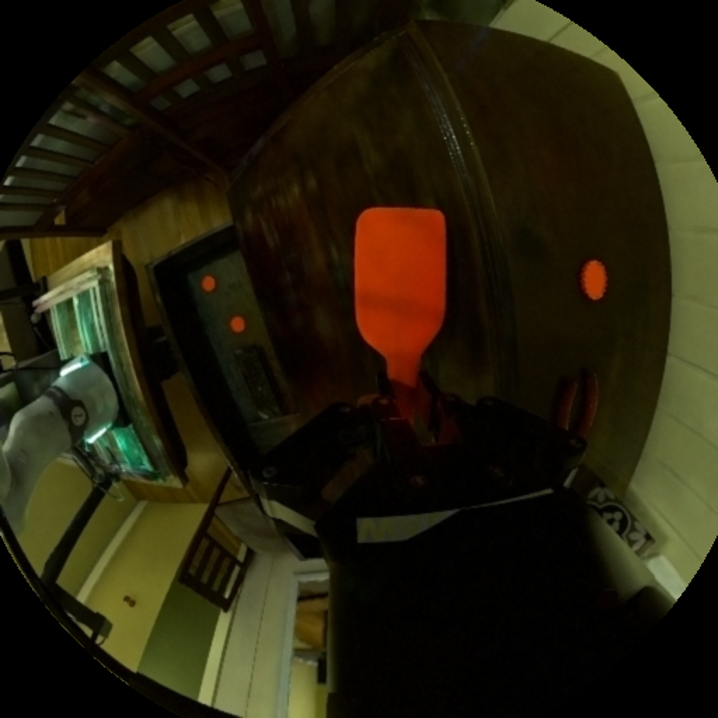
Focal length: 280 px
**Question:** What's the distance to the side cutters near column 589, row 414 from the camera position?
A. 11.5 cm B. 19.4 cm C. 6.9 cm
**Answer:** B.

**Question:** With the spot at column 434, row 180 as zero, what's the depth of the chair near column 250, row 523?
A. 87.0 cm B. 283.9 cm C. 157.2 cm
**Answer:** A.

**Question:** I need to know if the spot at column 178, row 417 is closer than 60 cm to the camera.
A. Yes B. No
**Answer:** B.

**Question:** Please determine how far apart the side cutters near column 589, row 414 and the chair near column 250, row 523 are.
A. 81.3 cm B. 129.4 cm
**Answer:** B.

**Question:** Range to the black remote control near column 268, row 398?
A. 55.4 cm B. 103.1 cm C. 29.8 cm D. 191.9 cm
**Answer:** A.

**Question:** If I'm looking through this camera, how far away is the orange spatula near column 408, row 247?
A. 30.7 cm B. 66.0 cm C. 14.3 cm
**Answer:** C.

